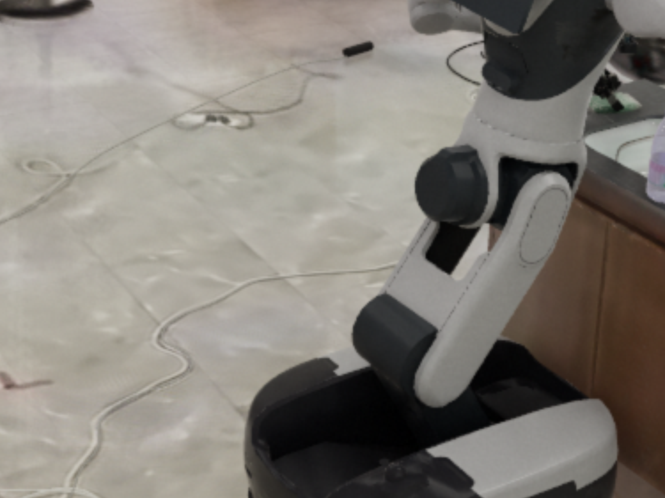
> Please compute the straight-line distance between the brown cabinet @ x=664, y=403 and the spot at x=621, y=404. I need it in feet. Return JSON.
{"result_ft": 0.5}
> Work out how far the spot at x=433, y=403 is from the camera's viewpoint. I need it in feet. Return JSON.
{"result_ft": 9.8}
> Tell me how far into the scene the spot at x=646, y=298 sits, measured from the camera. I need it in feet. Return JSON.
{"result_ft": 10.3}
